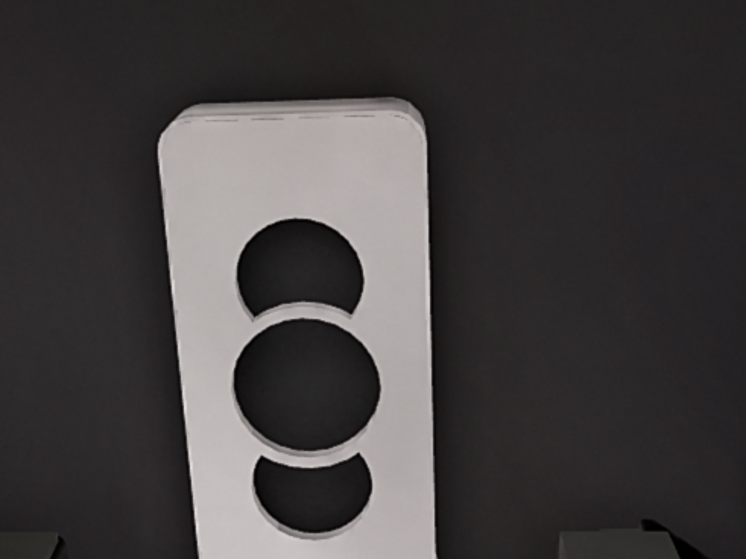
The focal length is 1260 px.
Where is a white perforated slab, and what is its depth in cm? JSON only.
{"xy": [239, 164], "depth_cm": 8.6}
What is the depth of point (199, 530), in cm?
9.7
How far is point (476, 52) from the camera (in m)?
0.089
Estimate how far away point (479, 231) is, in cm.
9.4
